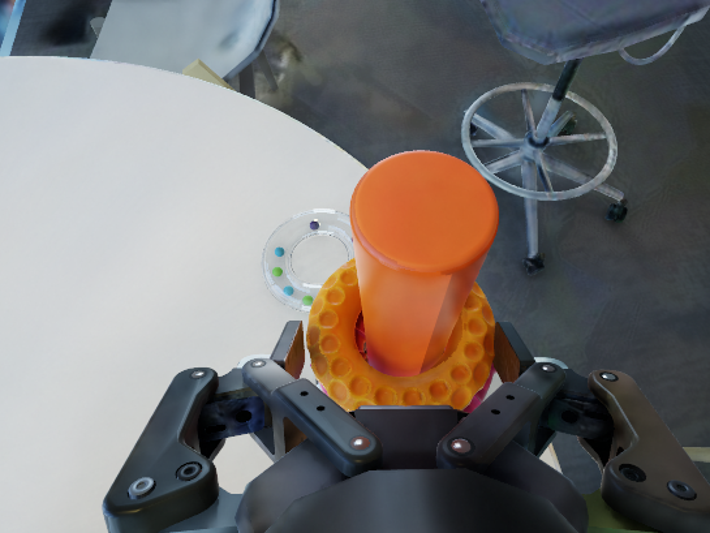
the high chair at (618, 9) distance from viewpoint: 94.5 cm.
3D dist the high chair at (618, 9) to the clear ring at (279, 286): 107.6 cm.
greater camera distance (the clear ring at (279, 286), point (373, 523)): The clear ring at (279, 286).
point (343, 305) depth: 20.3 cm.
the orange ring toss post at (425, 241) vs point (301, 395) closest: The orange ring toss post at (425, 241).
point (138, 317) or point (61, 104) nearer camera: Point (138, 317).
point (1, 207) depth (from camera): 37.1 cm.
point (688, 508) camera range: 9.2 cm.
